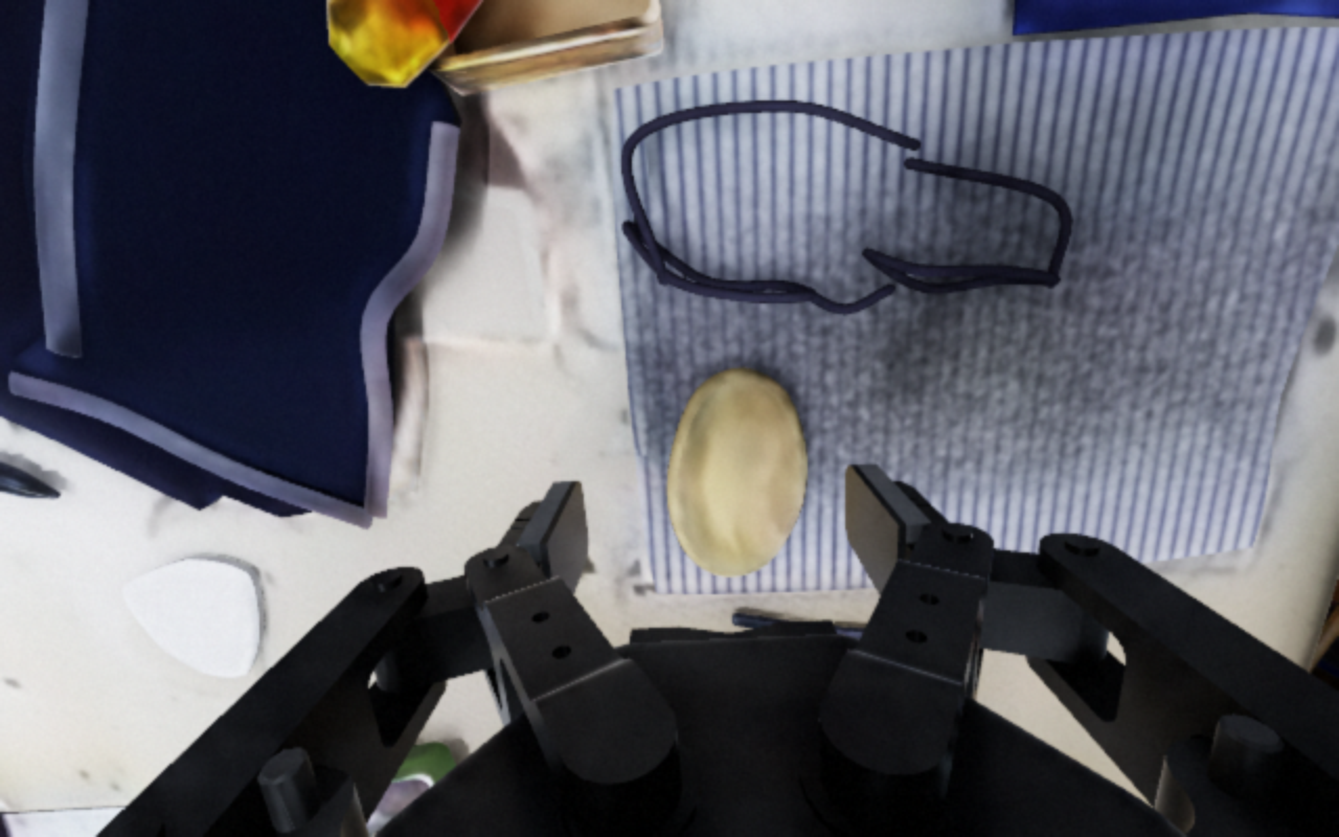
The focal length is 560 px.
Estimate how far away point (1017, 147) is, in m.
0.166
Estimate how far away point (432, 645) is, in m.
0.102
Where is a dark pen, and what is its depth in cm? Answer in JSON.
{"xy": [19, 484], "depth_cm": 20.0}
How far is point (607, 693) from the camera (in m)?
0.062
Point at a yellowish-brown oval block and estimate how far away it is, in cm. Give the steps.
Location: (756, 482)
Endpoints: (737, 368), (737, 577)
Size in the image = 577 − 368 = 209 px
Physical size ≈ 7.5 cm
Depth = focal length × physical size ÷ size in the image = 560 × 7.5 ÷ 209 = 20.1 cm
